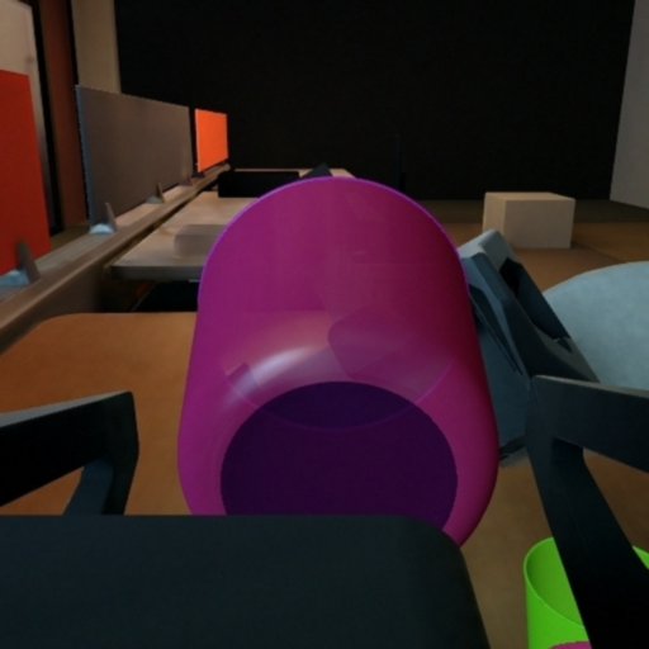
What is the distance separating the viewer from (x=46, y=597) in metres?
0.043

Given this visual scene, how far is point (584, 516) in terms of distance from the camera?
107mm

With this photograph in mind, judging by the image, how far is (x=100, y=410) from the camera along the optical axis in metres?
0.109

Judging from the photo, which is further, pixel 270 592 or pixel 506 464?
pixel 506 464

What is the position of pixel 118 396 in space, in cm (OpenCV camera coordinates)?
(-3.7, 1.3, 11.8)

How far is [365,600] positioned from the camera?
1.59 inches

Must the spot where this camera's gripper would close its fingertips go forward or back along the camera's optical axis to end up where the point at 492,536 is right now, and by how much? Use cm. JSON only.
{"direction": "forward", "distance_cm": 36.5}

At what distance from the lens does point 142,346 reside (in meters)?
0.918

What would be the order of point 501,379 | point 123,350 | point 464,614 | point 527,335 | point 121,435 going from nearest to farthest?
point 464,614 < point 121,435 < point 527,335 < point 501,379 < point 123,350

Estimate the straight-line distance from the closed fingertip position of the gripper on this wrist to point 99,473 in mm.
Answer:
45

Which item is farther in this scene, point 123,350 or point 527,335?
point 123,350

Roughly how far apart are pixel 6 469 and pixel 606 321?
0.320m

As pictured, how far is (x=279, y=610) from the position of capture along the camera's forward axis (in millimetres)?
40

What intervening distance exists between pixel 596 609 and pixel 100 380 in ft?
2.507

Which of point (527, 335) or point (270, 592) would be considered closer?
point (270, 592)

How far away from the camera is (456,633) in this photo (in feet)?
0.127

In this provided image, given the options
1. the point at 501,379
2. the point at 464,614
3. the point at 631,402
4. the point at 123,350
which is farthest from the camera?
the point at 123,350

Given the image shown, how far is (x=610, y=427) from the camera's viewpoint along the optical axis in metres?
0.093

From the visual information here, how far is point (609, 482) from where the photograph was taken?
570 millimetres

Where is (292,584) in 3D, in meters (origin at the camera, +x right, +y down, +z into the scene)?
(-0.002, 0.017, 0.042)

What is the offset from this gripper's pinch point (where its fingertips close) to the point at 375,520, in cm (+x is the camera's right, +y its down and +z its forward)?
(0.2, -0.4, -8.2)

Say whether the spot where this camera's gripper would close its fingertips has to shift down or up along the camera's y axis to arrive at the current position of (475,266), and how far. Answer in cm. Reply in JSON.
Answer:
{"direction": "up", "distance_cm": 3.2}

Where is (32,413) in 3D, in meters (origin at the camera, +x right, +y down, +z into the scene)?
(-0.041, 0.013, 0.091)

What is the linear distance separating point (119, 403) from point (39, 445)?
30 mm

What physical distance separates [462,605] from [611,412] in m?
0.061

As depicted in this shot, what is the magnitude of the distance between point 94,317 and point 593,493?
1037 mm
